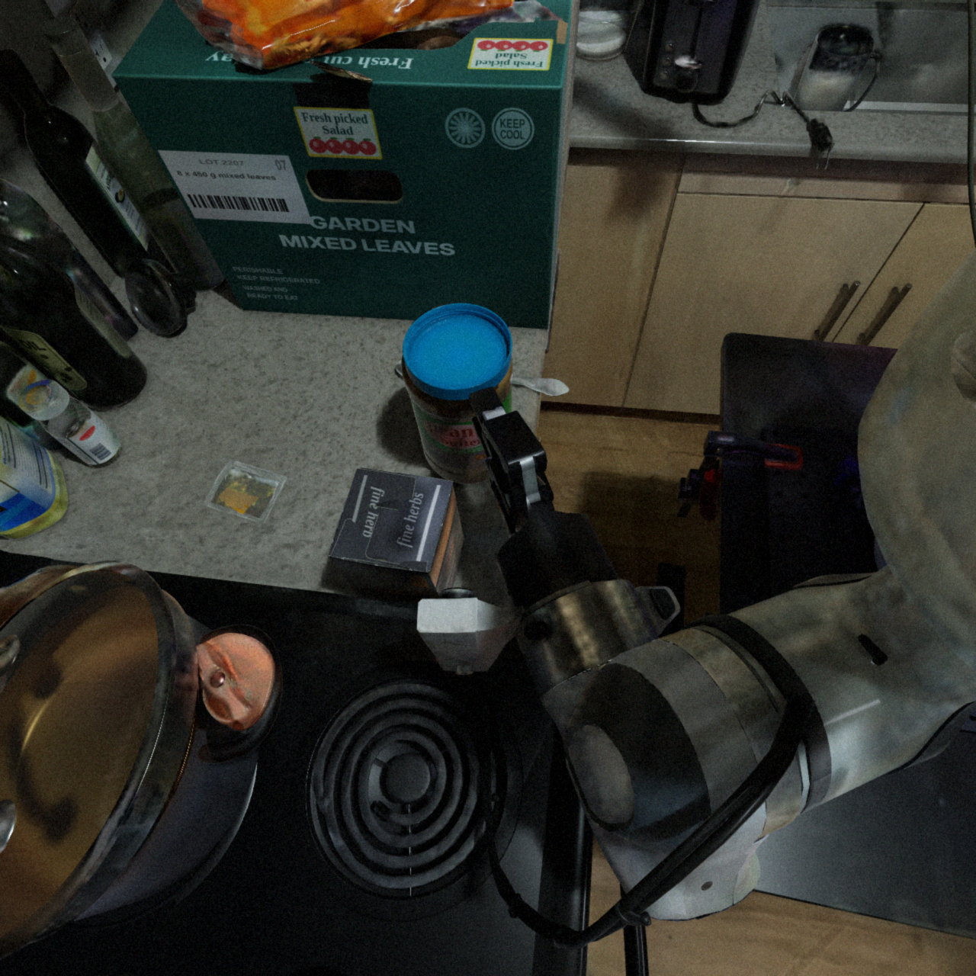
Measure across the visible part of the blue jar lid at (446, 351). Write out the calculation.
Real span ≈ 9.4 cm
Endpoints: (402, 351), (511, 351)
Span in pixels = 511 − 402 = 109 px
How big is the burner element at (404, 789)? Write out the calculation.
Real span ≈ 13.2 cm
Endpoints: (314, 795), (479, 785)
Span in pixels = √((479 − 314)² + (795 − 785)²) = 165 px
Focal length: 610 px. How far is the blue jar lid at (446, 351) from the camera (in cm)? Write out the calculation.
Depth = focal length × real span ÷ span in pixels = 610 × 9.4 ÷ 109 = 52.6 cm
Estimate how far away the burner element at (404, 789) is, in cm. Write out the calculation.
Depth = focal length × real span ÷ span in pixels = 610 × 13.2 ÷ 165 = 48.8 cm
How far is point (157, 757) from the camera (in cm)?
33.4
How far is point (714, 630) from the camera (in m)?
0.30
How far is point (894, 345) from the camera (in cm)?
128.6
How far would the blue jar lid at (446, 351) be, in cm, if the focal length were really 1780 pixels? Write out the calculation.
Depth = focal length × real span ÷ span in pixels = 1780 × 9.4 ÷ 109 = 153.5 cm
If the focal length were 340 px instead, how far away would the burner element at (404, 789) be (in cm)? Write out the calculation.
Depth = focal length × real span ÷ span in pixels = 340 × 13.2 ÷ 165 = 27.2 cm
